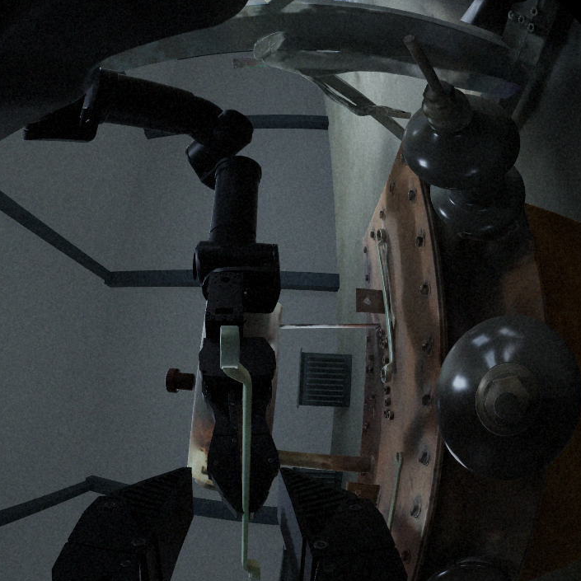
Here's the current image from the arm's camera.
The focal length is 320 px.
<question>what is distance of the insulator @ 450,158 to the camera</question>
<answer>26.3 cm</answer>
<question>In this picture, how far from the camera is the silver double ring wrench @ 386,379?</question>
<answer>49.6 cm</answer>
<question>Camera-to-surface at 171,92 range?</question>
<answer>42.1 cm</answer>
